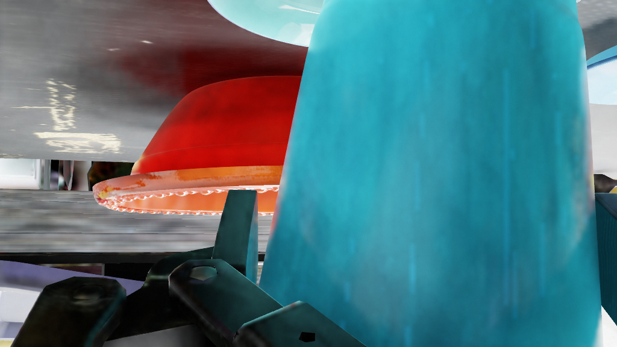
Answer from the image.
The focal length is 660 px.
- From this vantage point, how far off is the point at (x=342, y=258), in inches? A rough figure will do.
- It's roughly 5 inches from the lens.
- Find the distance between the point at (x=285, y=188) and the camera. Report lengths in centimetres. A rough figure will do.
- 15 centimetres.
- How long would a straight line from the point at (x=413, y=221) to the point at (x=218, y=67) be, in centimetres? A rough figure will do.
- It's about 17 centimetres.
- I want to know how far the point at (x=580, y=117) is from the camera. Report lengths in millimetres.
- 140 millimetres, roughly.
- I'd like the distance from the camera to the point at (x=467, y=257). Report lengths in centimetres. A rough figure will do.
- Close to 12 centimetres.
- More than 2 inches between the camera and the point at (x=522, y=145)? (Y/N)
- Y
